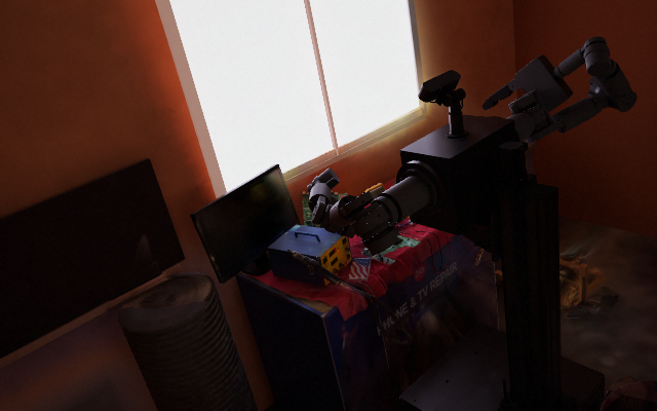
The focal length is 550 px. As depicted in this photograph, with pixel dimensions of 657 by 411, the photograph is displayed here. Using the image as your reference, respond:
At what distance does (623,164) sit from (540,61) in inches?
69.59

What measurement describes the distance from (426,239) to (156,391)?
1174mm

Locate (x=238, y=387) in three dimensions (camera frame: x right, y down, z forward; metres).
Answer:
(-0.339, 0.688, 2.088)

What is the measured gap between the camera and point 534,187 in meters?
1.534

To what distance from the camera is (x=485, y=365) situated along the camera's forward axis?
6.845 feet

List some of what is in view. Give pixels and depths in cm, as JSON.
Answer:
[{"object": "black monitor", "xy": [219, 226], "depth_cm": 207.3}, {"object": "hot air gun", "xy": [332, 276], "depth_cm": 196.0}, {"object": "large ribbed cylinder", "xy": [193, 358], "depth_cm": 190.5}, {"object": "looping cable", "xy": [361, 291], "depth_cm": 195.7}, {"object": "flag patterned box", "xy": [356, 269], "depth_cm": 209.2}]

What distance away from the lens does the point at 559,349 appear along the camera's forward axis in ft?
5.717

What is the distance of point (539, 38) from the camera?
3.322m

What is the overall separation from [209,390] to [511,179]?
1263 mm

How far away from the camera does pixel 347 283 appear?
2015mm

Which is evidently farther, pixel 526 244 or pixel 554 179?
pixel 554 179

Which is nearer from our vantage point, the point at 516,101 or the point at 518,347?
the point at 518,347

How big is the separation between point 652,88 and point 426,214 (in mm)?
2119

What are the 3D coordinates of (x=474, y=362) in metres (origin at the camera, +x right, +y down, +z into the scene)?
(0.559, 0.598, 2.111)

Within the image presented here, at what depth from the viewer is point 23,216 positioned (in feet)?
5.761

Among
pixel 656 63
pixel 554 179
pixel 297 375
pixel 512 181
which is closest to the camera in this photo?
pixel 512 181

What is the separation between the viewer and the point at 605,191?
11.245ft

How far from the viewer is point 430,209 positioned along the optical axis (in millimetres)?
1553
